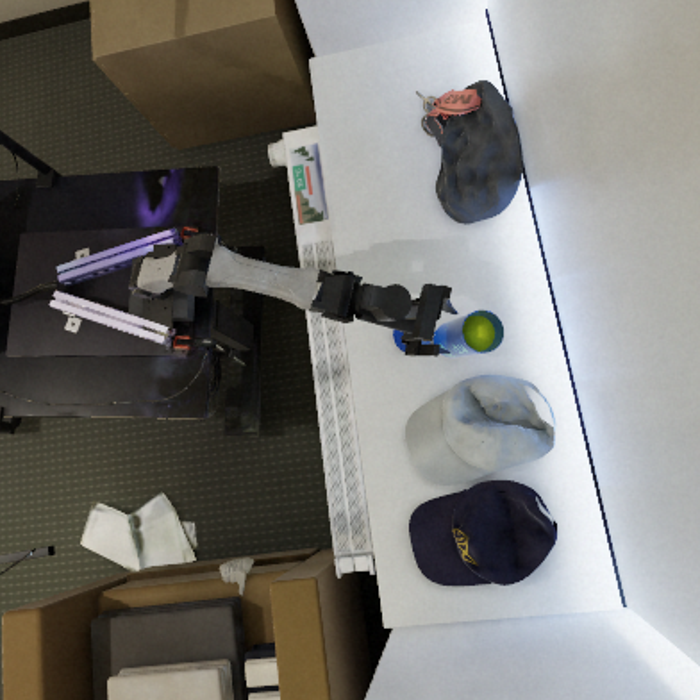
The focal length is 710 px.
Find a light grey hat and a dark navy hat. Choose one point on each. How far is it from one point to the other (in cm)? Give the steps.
Light grey hat: pixel (456, 431), depth ~ 136.4 cm
Dark navy hat: pixel (488, 525), depth ~ 131.8 cm
Gap across the image ~ 17.3 cm
Depth gap = 136.4 - 131.8 = 4.6 cm
Distance = sqrt(gap across the image**2 + depth gap**2) = sqrt(17.3**2 + 4.6**2) = 17.9 cm
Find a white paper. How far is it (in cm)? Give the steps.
Location: (152, 540)
Edge pixels: (80, 542), (194, 524)
Size in the image = sqrt((194 - 80)**2 + (542 - 524)**2) = 115 px
Physical size ~ 37.2 cm
Depth = focal length * physical size / size in the image = 710 * 37.2 / 115 = 229.7 cm
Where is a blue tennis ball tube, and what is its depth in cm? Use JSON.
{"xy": [447, 336], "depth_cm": 132.2}
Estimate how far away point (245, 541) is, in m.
2.212
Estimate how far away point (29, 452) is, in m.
2.433
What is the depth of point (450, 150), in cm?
149.6
